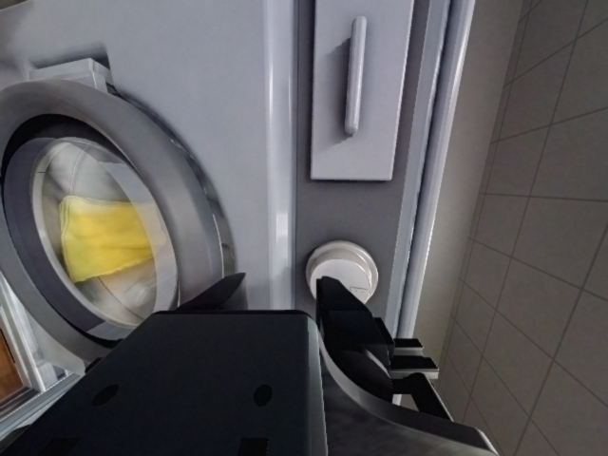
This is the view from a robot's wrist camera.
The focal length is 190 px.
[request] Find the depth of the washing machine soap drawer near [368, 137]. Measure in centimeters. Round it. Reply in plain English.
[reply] The washing machine soap drawer near [368, 137] is at a depth of 11 cm.
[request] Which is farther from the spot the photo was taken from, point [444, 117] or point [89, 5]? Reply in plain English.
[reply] Of point [444, 117] and point [89, 5], the more distant from the viewpoint is point [89, 5].
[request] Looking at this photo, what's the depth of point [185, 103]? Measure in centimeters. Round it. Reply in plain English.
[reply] The distance between the lens and point [185, 103] is 12 cm.
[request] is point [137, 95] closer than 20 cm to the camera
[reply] yes
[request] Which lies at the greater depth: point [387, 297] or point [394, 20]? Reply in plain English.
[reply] Of point [387, 297] and point [394, 20], the one with the larger depth is point [387, 297].
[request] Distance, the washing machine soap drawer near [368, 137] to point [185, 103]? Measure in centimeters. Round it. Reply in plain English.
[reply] distance from the washing machine soap drawer near [368, 137] to point [185, 103] is roughly 12 cm
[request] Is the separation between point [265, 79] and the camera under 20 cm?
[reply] yes
